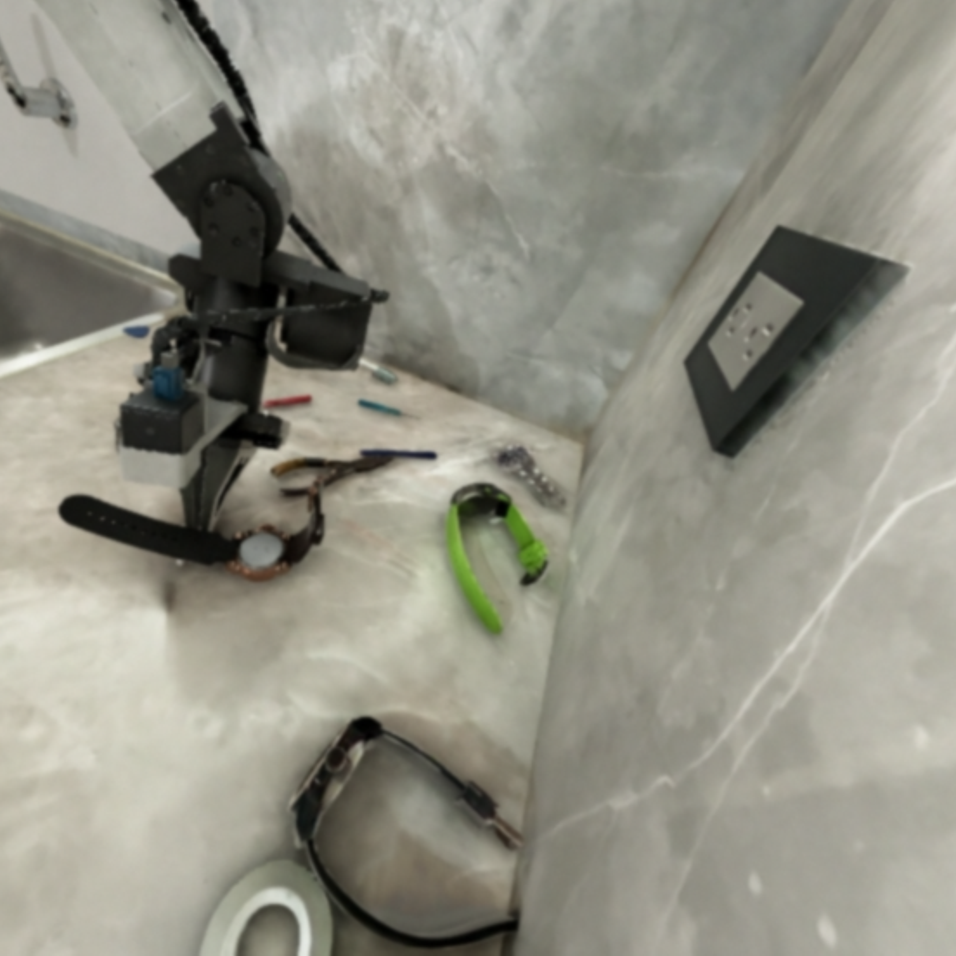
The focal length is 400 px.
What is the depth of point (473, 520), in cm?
38.5
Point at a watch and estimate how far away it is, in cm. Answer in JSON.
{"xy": [480, 501], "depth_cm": 36.7}
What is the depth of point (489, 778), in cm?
24.1
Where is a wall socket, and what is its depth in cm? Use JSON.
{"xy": [764, 359], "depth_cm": 17.0}
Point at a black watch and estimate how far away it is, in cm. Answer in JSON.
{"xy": [463, 795], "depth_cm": 21.1}
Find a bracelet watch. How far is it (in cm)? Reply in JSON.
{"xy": [513, 456], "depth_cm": 44.1}
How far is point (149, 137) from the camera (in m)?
0.217
